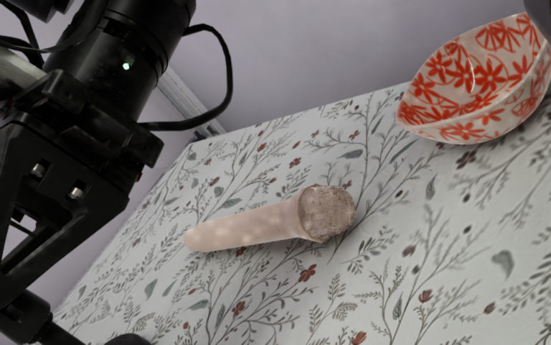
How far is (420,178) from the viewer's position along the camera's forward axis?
0.64 metres

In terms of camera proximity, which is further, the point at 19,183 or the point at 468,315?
the point at 468,315

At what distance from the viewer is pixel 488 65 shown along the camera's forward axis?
671 mm

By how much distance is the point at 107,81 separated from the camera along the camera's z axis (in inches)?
15.23

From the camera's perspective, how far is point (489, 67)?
67.0cm

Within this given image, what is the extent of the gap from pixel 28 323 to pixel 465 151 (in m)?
0.40

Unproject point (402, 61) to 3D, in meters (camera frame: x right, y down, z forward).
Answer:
(0.147, -0.128, 0.874)

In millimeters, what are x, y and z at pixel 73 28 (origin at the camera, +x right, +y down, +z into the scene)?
(-107, -76, 402)

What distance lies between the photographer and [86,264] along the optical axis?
3.373 feet

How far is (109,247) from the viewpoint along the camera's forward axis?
1.01 m

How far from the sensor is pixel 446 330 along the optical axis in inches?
19.21

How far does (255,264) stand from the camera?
716 mm

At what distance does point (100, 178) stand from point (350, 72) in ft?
2.01

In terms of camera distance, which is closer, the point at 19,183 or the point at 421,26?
the point at 19,183

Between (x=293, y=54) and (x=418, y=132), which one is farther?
(x=293, y=54)

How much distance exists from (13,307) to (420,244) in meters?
0.31

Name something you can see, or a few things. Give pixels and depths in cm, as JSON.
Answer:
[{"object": "beige microphone", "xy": [253, 231], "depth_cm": 70.4}]

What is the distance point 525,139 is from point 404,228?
11.6 centimetres
